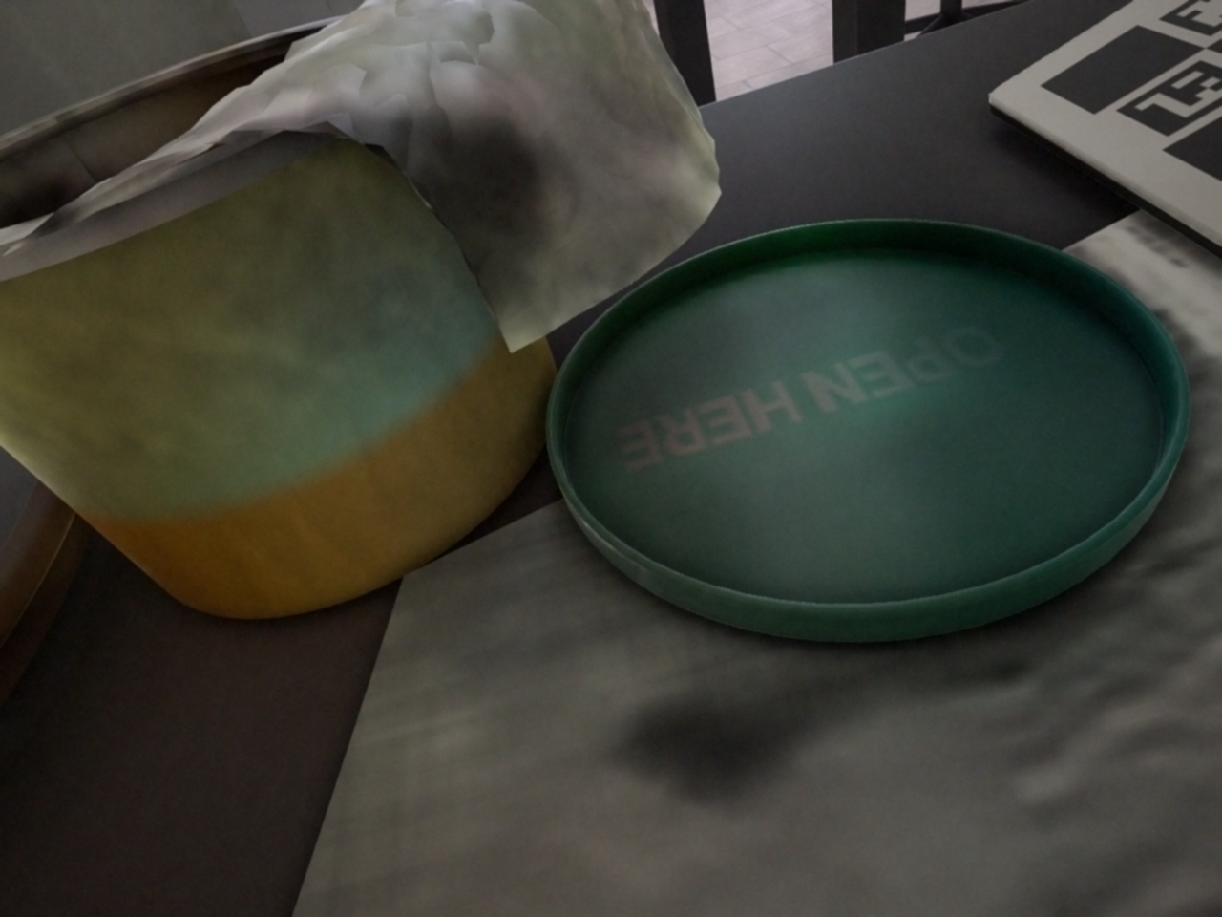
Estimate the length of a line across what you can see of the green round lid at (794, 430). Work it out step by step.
Real span ~ 8.7 cm
Endpoints: (546, 430), (1187, 430)
Apparent span = 1187 - 546 = 641 px
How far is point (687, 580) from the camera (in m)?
0.082
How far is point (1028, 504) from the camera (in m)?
0.085
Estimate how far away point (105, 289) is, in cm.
6.9
